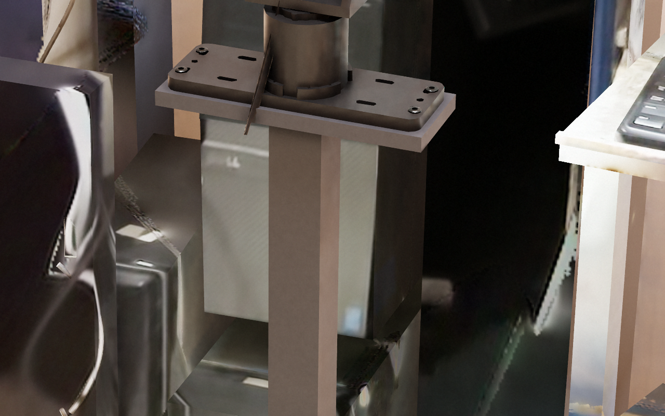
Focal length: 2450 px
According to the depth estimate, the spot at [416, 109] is 1.8 metres from the camera.
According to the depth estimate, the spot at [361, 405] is 2.5 metres from the camera.
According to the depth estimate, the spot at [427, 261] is 2.4 metres from the camera.
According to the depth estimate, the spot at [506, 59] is 2.2 metres from the camera.
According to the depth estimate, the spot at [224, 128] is 2.3 metres from the camera.
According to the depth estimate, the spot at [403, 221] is 2.4 metres from the camera.
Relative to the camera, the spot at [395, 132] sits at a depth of 1.8 metres.
